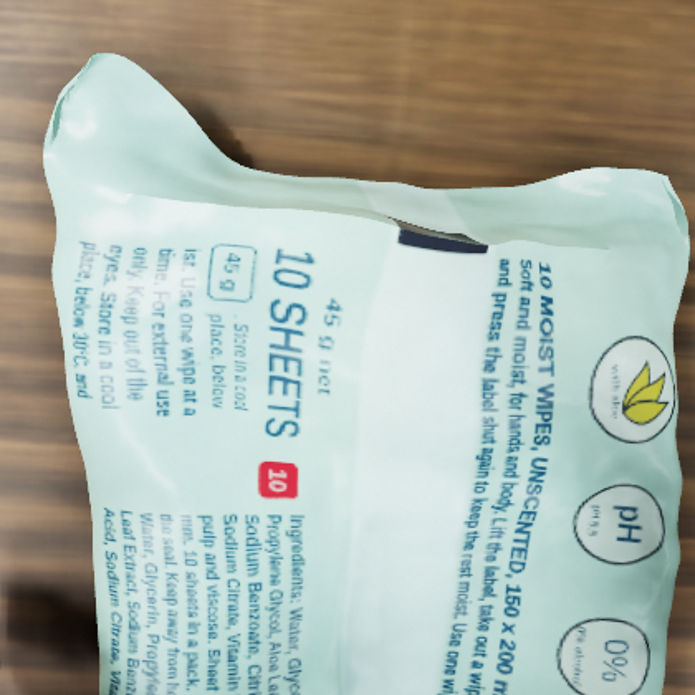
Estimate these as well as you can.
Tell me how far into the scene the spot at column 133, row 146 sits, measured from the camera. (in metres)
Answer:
0.089 metres
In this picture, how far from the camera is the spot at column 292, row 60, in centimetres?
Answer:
10.2 centimetres
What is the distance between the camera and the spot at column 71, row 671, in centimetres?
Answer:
11.6 centimetres
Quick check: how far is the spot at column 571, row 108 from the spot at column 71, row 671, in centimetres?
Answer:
10.8 centimetres
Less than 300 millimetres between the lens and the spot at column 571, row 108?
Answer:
yes
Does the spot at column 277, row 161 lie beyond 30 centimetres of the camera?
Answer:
no
